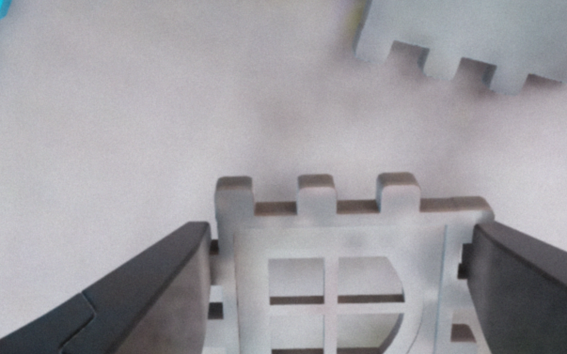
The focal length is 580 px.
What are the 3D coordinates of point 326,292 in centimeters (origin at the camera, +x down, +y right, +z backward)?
(2.1, 0.8, -11.2)

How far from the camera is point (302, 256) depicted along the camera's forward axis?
108 mm

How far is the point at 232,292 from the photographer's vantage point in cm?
11.0

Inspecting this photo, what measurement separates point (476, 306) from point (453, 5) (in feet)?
0.184

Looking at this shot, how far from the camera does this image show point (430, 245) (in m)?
0.108

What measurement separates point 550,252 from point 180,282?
0.055 metres

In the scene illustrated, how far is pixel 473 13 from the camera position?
0.369ft

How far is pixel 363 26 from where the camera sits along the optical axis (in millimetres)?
113

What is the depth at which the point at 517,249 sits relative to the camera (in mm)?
91

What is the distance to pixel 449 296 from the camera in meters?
0.111

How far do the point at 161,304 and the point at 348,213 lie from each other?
39 mm

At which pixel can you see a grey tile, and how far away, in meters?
[428,281], 0.111 meters

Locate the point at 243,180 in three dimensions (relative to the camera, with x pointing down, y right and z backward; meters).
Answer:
(0.000, -0.007, -0.103)

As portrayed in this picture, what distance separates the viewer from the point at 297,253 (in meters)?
0.108
